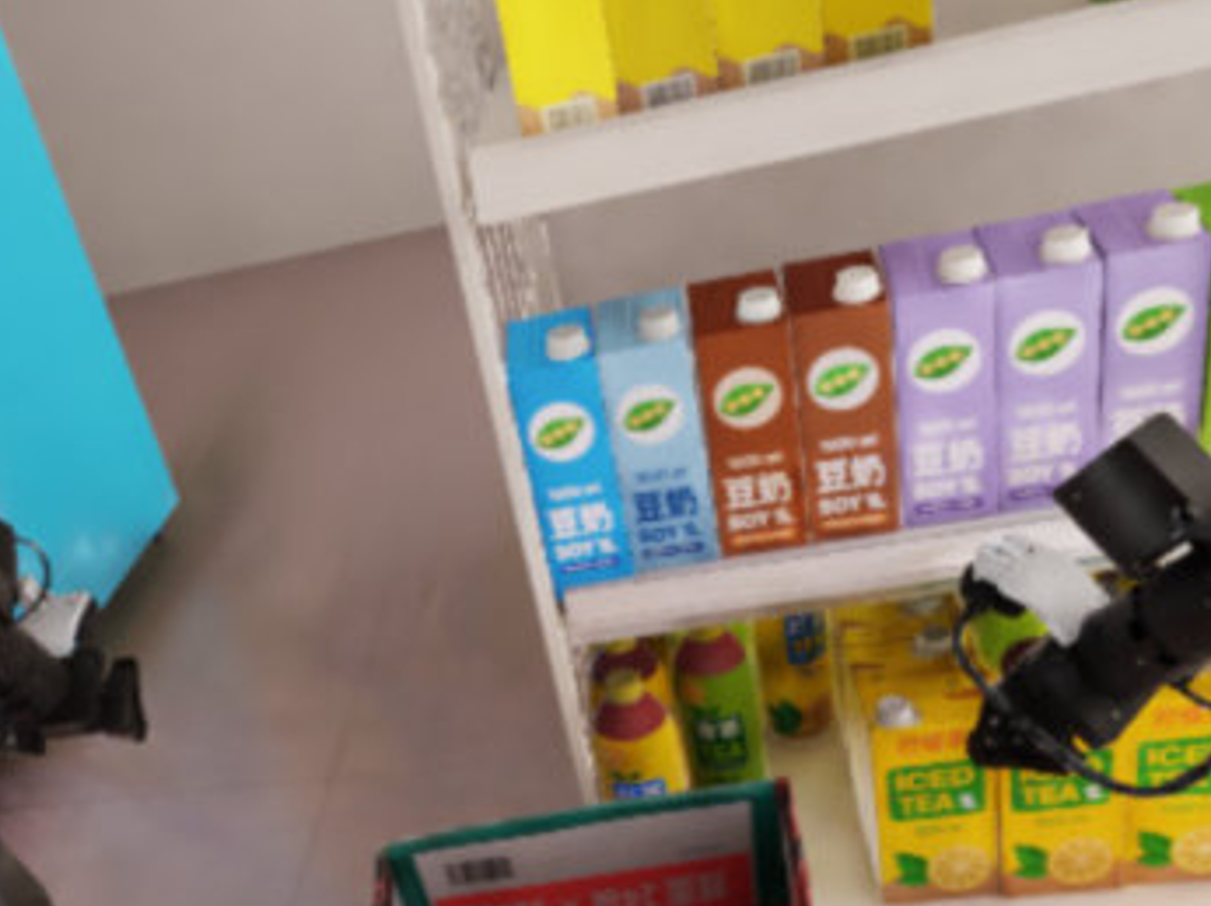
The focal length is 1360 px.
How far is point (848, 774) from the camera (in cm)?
133.6
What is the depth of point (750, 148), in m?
0.83
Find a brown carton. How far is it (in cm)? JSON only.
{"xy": [859, 418], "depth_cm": 94.0}
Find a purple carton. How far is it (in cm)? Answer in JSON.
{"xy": [1034, 379], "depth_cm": 91.3}
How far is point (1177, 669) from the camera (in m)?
0.76
